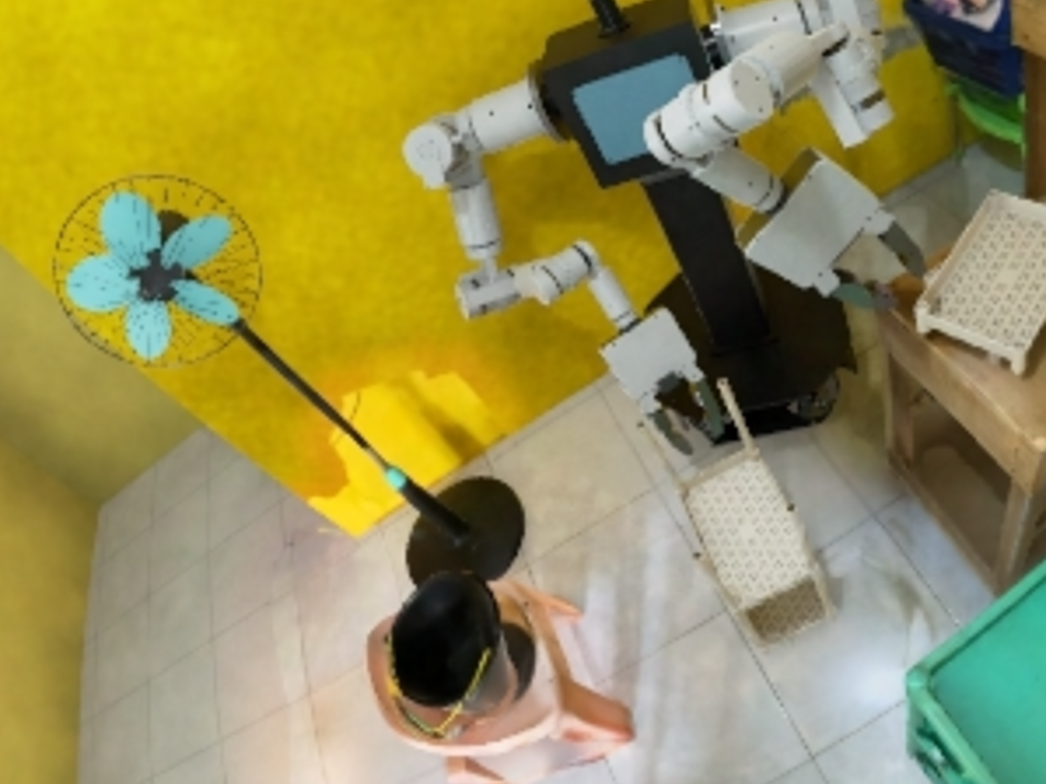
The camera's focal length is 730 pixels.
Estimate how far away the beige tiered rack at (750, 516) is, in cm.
148.3
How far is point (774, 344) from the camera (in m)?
1.700
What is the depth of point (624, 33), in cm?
113.3
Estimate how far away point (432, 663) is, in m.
1.470
